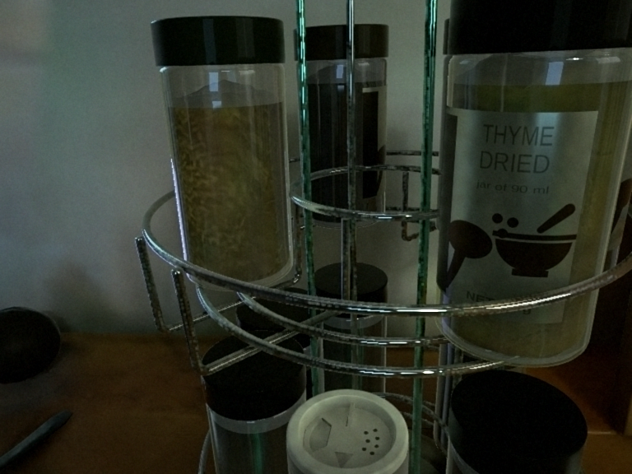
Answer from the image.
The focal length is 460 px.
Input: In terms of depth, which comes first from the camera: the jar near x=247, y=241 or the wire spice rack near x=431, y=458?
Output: The jar.
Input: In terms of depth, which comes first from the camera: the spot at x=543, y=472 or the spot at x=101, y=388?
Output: The spot at x=543, y=472.
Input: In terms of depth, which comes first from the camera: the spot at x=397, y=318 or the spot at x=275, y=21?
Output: The spot at x=275, y=21.
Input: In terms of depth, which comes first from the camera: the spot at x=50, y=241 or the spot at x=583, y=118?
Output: The spot at x=583, y=118.
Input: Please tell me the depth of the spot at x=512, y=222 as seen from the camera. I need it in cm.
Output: 10.8 cm.
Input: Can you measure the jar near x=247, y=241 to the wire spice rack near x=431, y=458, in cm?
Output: 18.6 cm.
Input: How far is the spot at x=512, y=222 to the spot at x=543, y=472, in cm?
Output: 8.7 cm.
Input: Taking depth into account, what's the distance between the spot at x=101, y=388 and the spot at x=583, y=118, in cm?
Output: 36.1 cm.
